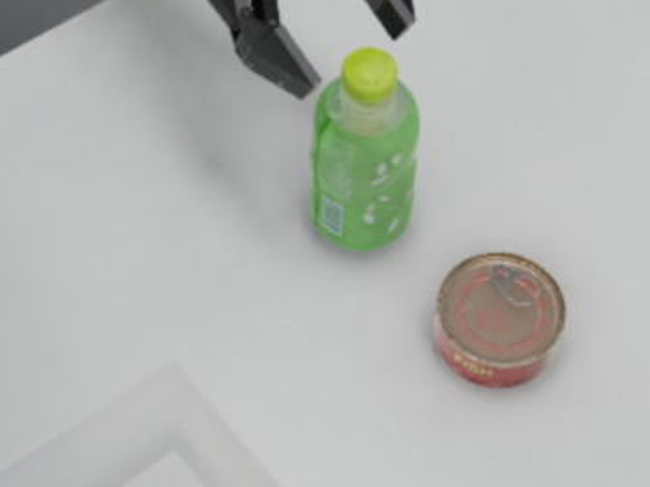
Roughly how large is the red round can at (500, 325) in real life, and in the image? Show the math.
Actual size: about 8.1 cm
Endpoints: (500, 251), (500, 387)
Size in pixels = 387 - 251 = 136 px
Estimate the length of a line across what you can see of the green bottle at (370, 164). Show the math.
Actual size: about 6.2 cm
Endpoints: (309, 159), (415, 168)
Size in pixels = sqrt((415 - 309)^2 + (168 - 159)^2) = 106 px
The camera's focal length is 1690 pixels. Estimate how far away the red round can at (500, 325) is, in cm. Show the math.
Distance = focal length * actual size / size in pixels = 1690 * 8.1 / 136 = 100.7 cm
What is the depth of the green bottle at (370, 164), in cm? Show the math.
Distance = focal length * actual size / size in pixels = 1690 * 6.2 / 106 = 98.8 cm
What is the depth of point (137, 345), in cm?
98.7
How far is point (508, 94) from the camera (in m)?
1.097
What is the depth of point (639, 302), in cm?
102.2
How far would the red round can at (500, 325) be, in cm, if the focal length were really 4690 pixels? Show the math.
Distance = focal length * actual size / size in pixels = 4690 * 8.1 / 136 = 279.3 cm
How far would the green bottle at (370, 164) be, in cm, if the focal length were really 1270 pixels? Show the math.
Distance = focal length * actual size / size in pixels = 1270 * 6.2 / 106 = 74.3 cm
